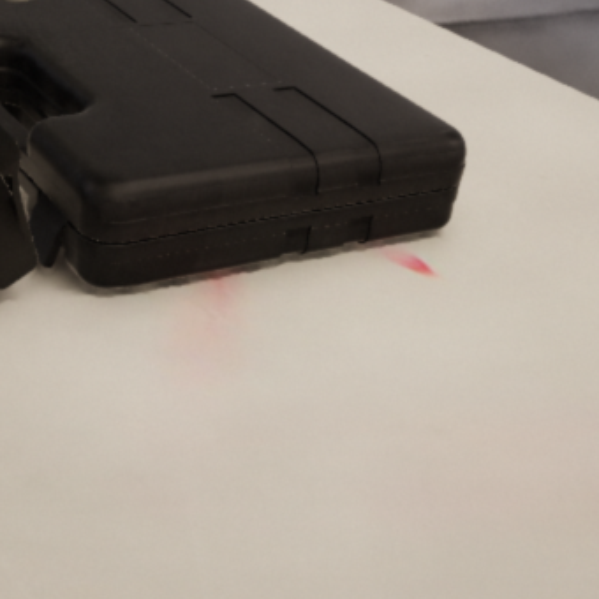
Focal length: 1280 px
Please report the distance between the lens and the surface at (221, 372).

53.1 centimeters

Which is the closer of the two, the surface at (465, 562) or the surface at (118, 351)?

the surface at (465, 562)

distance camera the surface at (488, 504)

48.4 centimeters

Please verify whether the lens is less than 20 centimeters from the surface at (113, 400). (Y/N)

N

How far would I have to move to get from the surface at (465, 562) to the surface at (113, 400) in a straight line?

14.9 centimeters

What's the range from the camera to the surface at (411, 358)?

56.3 centimeters

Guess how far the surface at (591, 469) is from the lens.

51.3 centimeters

